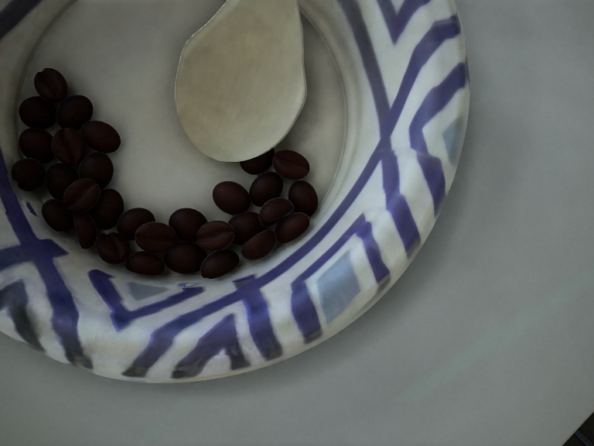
Q1. I want to know how far the brown bean at (x=288, y=228) is from the camera.
A: 10.5 centimeters
B: 20.9 centimeters
A1. B

Q2. What's the camera depth reading for the spoon at (x=234, y=55)?
A: 5.2 centimeters
B: 10.6 centimeters
C: 21.3 centimeters
D: 43.0 centimeters
A2. C

Q3. Give me the depth of the spot at (x=561, y=368).
A: 11.1 centimeters
B: 21.6 centimeters
A3. B

Q4. Estimate the camera's range to the spot at (x=157, y=356).
A: 35.5 centimeters
B: 17.5 centimeters
A4. B

Q5. Less than 10 centimeters between the lens and the spot at (x=16, y=147)?
A: No
B: Yes
A5. A

Q6. what is distance of the spot at (x=207, y=187) to the camera
A: 21.8 centimeters
B: 43.4 centimeters
C: 30.8 centimeters
D: 61.3 centimeters
A6. A

Q7. So how far away from us is the spot at (x=54, y=403) in this picture?
A: 117.9 centimeters
B: 20.9 centimeters
C: 66.2 centimeters
D: 37.2 centimeters
A7. B

Q8. From the spoon at (x=234, y=55), how far is the brown bean at (x=288, y=228)?
A: 1.8 centimeters
B: 5.2 centimeters
C: 2.6 centimeters
D: 3.7 centimeters
A8. B

